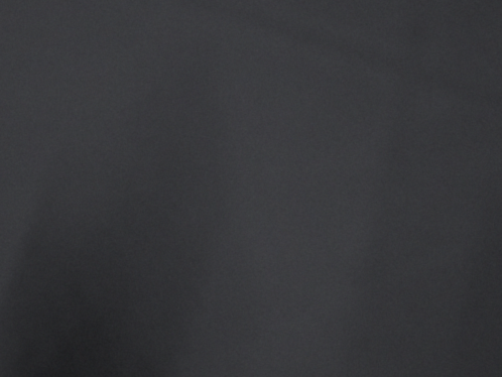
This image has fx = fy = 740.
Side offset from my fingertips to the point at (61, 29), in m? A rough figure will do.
Just about 0.02 metres to the left.
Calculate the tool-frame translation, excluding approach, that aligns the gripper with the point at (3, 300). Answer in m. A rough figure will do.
Move 0.03 metres to the left and 0.04 metres down.
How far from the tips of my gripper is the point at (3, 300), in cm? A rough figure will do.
Estimated at 7 centimetres.
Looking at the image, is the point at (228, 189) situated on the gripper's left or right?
From what I can see, right.
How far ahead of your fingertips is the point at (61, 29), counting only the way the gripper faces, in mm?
Looks like 97 millimetres.
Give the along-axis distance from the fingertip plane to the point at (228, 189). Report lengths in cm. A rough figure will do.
Something like 8 centimetres.
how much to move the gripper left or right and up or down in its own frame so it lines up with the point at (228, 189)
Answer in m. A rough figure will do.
Aligning the claw with the point at (228, 189) in gripper coordinates takes 0.02 metres to the right and 0.03 metres down.
